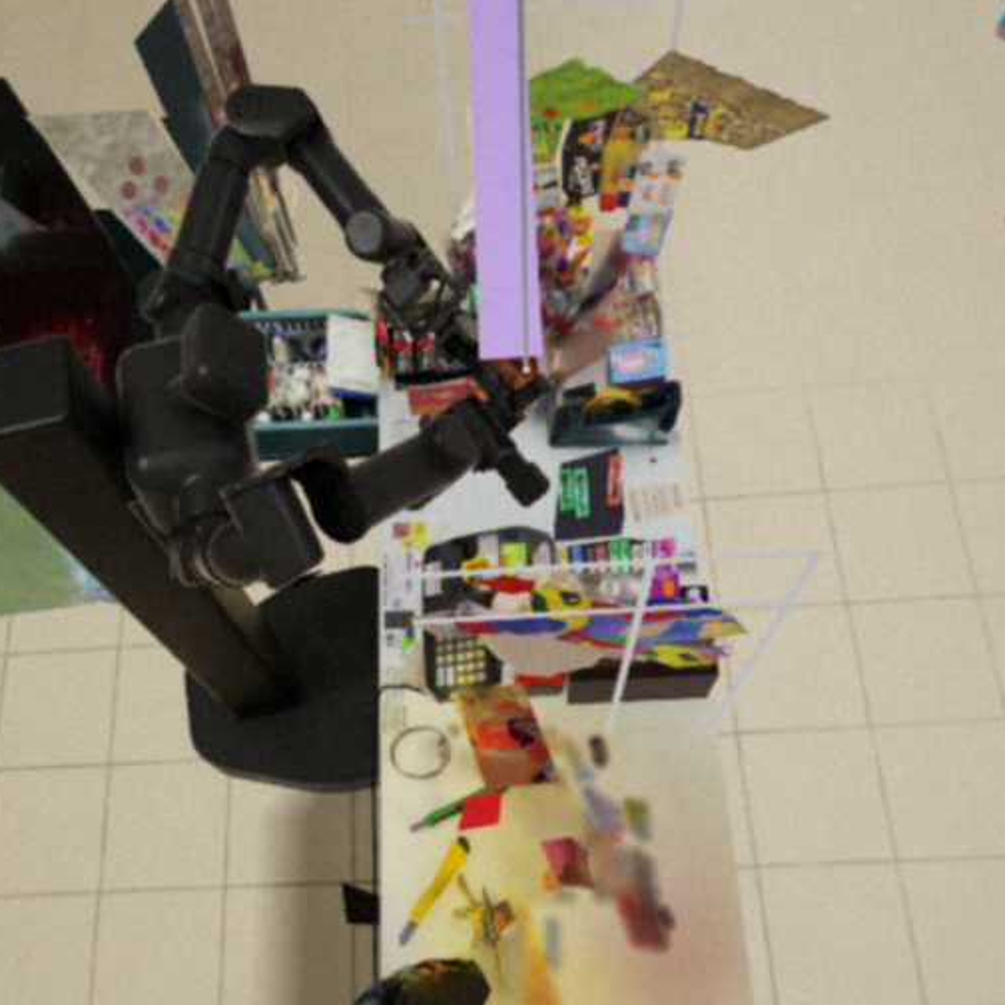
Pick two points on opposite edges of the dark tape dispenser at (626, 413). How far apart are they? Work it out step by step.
True size ~ 22.6 cm
Endpoints: (546, 417), (679, 412)
Apparent size = sqrt((679 - 546)**2 + (417 - 412)**2) = 133 px
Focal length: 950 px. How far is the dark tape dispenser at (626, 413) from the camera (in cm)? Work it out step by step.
Distance from the camera = focal length * true size / apparent size = 950 * 22.6 / 133 = 161.4 cm
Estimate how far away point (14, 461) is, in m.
1.313
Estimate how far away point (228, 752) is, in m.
2.417
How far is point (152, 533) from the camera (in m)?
1.518
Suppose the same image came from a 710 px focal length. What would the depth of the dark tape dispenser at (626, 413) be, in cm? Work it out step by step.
Distance from the camera = focal length * true size / apparent size = 710 * 22.6 / 133 = 120.6 cm
